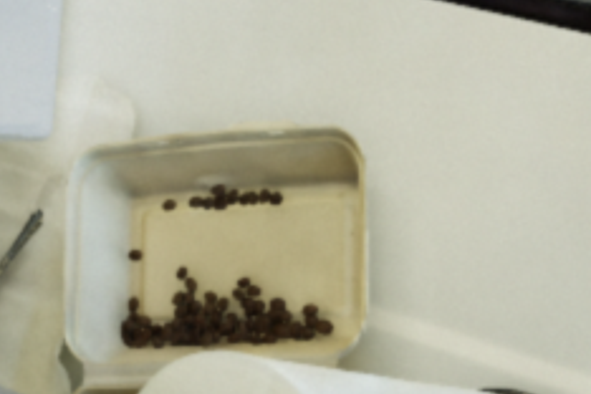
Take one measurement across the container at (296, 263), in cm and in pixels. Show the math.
Actual size: about 22.1 cm
Opposite edges: (63, 283), (368, 265)
Size in pixels = sqrt((368 - 63)^2 + (283 - 265)^2) = 306 px
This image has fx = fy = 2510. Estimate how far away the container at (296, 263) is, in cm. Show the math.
Depth = focal length * actual size / size in pixels = 2510 * 22.1 / 306 = 181.3 cm
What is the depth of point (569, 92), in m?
1.603
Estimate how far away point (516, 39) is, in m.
1.634
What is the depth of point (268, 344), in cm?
169.0
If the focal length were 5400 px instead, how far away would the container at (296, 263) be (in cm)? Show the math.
Depth = focal length * actual size / size in pixels = 5400 * 22.1 / 306 = 390.0 cm
